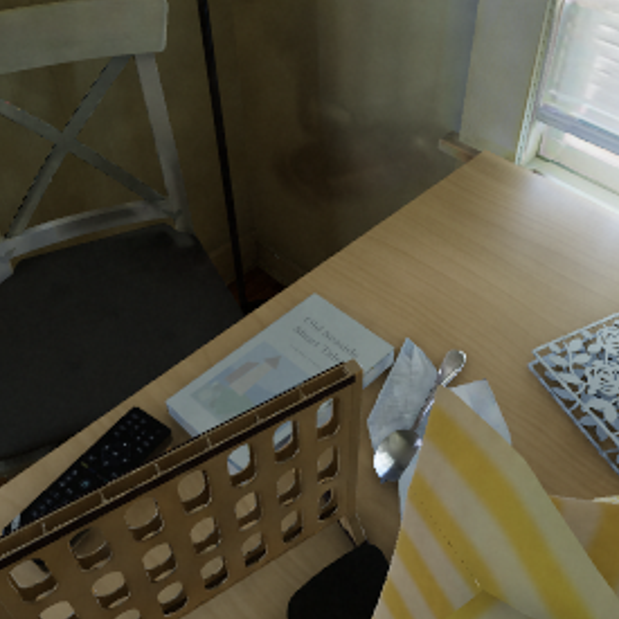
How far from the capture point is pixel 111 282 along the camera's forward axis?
1.26 meters

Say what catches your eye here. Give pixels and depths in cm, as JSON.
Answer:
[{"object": "napkin", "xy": [408, 404], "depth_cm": 76.0}]

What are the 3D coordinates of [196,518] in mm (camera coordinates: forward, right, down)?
(503, -75, 139)

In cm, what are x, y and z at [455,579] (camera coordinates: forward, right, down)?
(8.3, 1.7, 3.0)

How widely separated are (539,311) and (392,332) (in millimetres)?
185

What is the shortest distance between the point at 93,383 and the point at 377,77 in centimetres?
72.0

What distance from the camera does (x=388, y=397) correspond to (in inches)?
30.14

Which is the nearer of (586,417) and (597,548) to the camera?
(597,548)

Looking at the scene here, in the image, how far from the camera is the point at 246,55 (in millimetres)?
1514

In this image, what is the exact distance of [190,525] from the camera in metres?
0.50

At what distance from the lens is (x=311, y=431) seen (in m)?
0.51

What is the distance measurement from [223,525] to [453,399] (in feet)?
1.55

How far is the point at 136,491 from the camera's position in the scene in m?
0.44

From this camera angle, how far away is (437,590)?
8.7 centimetres

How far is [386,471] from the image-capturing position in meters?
0.70
